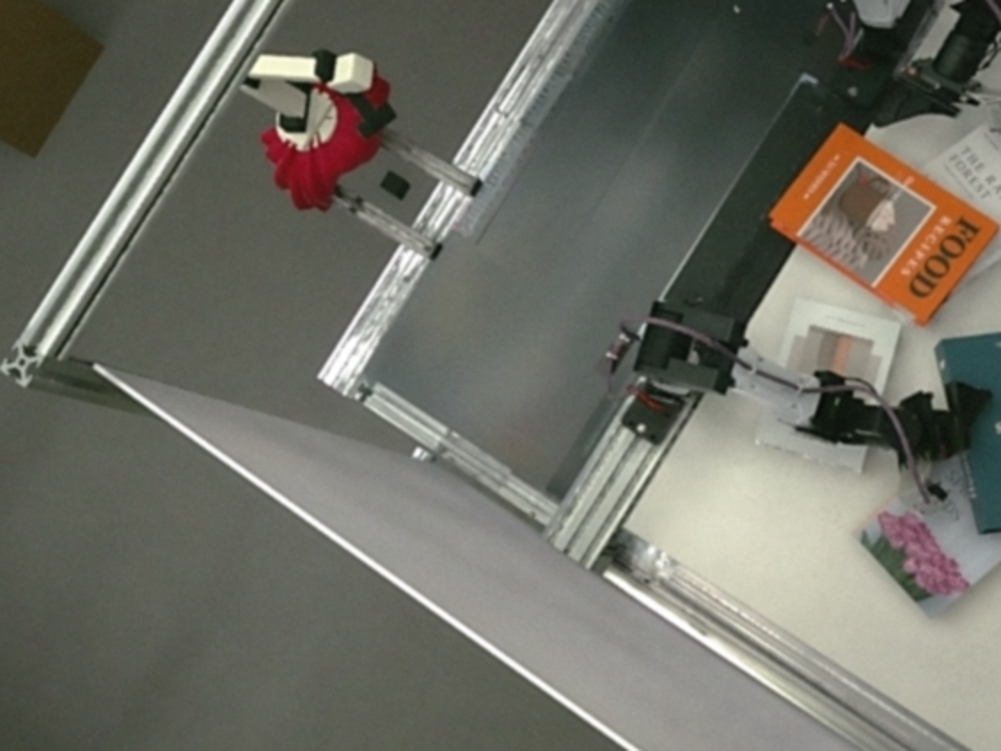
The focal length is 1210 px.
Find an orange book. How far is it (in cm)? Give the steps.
Position in the image: (907, 233)
Opposite edges: (804, 169), (962, 276)
Apparent size = sqrt((962 - 804)**2 + (276 - 169)**2) = 191 px
Physical size ~ 27.2 cm
Depth = focal length * physical size / apparent size = 1210 * 27.2 / 191 = 172.3 cm
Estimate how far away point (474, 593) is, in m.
1.086
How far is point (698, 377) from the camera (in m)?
1.443
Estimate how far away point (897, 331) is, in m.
1.756
